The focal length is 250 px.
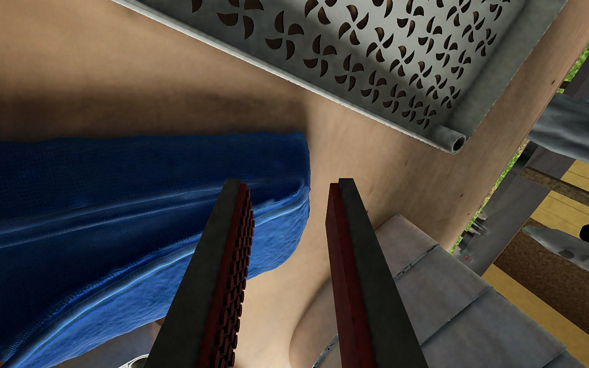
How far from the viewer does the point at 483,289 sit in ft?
0.679

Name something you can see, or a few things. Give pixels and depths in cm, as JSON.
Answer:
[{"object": "white shelf panel", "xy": [488, 76], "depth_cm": 20.8}]

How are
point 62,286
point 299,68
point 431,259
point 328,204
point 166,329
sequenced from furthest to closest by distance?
1. point 431,259
2. point 299,68
3. point 62,286
4. point 328,204
5. point 166,329

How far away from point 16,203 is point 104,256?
37 millimetres

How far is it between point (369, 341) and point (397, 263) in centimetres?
22.4

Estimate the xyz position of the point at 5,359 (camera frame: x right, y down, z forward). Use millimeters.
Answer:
(-136, 83, 120)

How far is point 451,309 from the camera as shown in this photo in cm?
20.8

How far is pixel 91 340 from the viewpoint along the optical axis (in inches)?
5.03

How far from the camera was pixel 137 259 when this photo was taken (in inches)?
4.78

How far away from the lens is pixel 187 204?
121 mm

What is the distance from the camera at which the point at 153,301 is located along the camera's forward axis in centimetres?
12.7

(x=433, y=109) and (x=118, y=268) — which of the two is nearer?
(x=118, y=268)

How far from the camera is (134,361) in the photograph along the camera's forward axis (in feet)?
0.569

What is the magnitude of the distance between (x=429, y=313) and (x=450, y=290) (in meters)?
0.026

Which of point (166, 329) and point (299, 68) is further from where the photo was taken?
point (299, 68)

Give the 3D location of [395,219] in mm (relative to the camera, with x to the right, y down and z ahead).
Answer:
(110, 39, 279)

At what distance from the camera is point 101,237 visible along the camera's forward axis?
11.0 cm

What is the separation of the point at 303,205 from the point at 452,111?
17.1 centimetres
